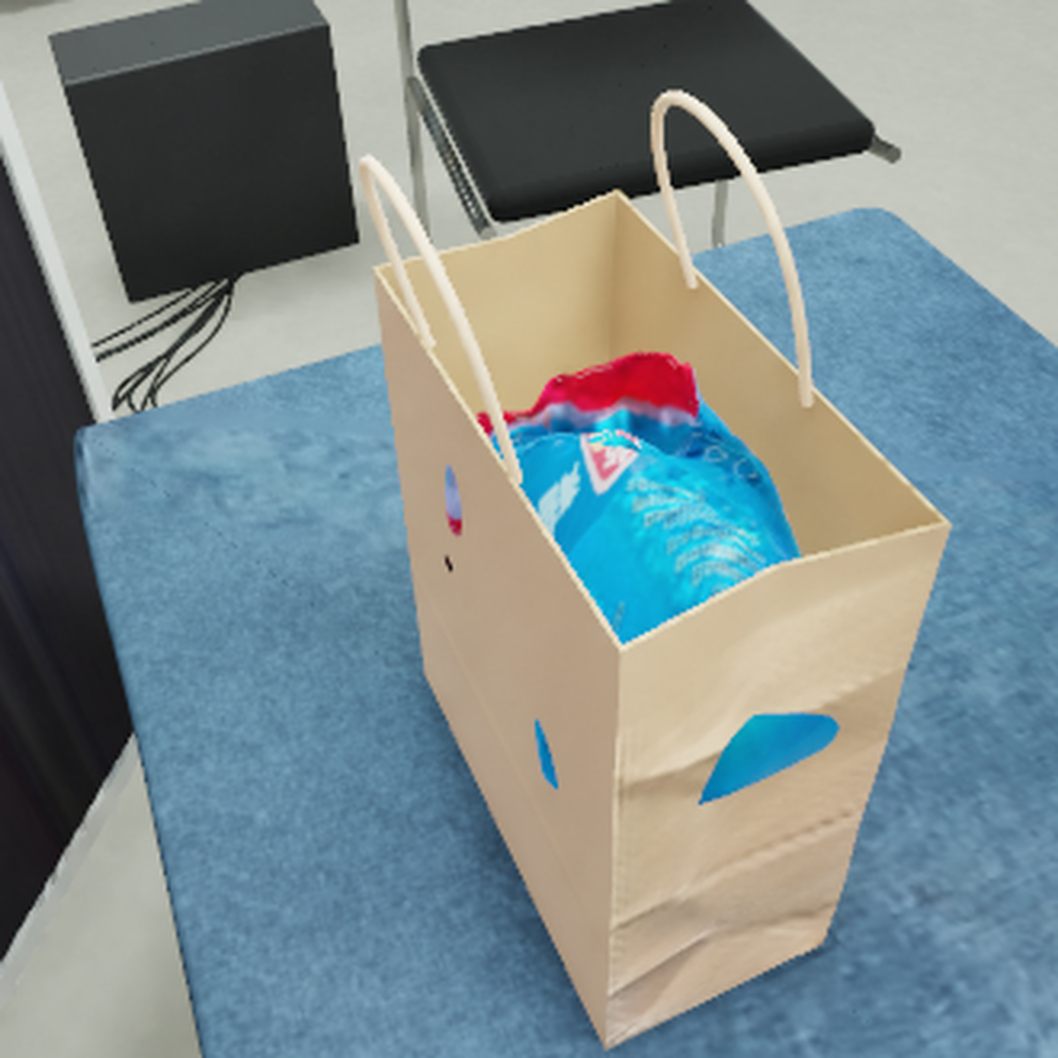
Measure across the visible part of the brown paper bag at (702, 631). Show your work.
Actual size ~ 29.7 cm
Endpoints: (512, 234), (836, 908)
Apparent size = sqrt((836 - 512)**2 + (908 - 234)**2) = 748 px
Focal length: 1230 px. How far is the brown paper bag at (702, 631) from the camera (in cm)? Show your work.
Distance from the camera = focal length * actual size / apparent size = 1230 * 29.7 / 748 = 48.8 cm
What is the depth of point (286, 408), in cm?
81.5
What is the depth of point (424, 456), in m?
0.48
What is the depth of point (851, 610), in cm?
36.5
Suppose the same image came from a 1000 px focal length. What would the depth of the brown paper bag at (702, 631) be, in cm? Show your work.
Distance from the camera = focal length * actual size / apparent size = 1000 * 29.7 / 748 = 39.7 cm
